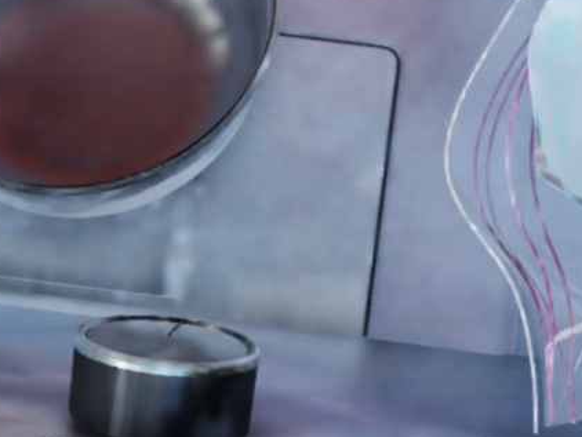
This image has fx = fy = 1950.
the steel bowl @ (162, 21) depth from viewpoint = 25 inches
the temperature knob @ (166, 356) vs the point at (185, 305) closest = the temperature knob @ (166, 356)
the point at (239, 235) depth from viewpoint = 25 inches
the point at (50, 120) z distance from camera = 25 inches
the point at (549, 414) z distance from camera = 19 inches
